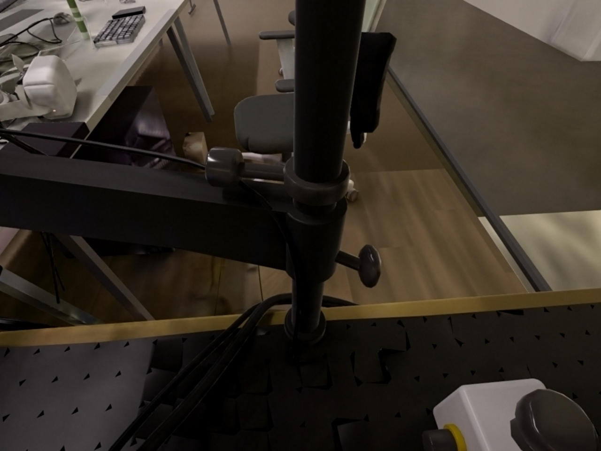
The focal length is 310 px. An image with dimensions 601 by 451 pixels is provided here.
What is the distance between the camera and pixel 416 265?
52.95 inches

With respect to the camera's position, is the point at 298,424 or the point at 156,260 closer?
the point at 298,424

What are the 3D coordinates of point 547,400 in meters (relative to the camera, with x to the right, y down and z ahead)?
(0.161, 0.114, 0.205)

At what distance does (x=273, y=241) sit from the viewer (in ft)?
0.76

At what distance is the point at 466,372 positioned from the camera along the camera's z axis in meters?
0.32

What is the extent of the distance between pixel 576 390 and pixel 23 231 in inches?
76.42

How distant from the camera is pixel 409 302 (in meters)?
0.39

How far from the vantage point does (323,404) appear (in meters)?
0.30

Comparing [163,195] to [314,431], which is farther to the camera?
[314,431]

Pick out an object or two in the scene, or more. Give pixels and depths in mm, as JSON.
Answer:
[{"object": "keyboard", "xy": [112, 36], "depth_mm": 1111}, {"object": "green striped cylinder", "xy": [81, 28], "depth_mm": 1109}, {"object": "headset", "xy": [48, 90], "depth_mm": 669}]

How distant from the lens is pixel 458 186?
171.6cm

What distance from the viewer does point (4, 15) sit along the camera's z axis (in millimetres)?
1350

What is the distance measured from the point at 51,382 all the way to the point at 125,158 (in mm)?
873

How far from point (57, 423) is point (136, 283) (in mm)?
1079

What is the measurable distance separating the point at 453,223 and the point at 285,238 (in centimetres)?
150.1

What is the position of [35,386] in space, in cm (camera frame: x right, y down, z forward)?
(-25.7, 15.6, 30.5)

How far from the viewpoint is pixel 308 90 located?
14.9 cm
